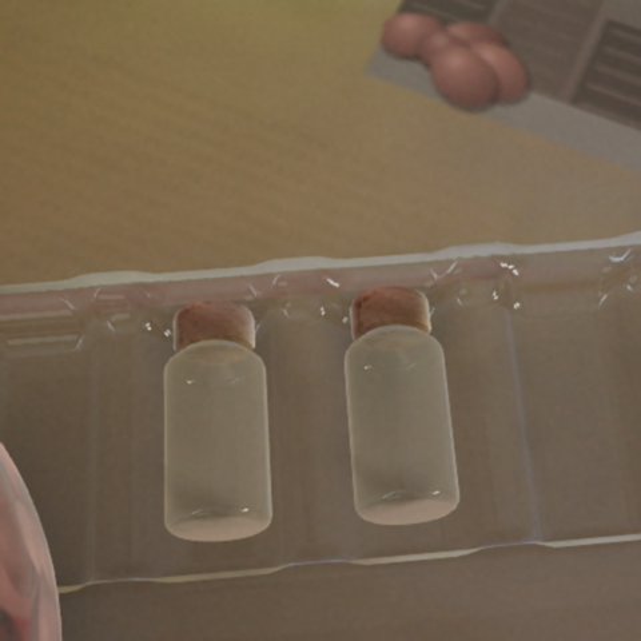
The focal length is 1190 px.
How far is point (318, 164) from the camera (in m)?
0.259
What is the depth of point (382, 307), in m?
0.219
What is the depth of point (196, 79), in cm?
26.8
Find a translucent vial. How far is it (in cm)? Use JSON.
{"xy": [406, 401], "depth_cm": 20.9}
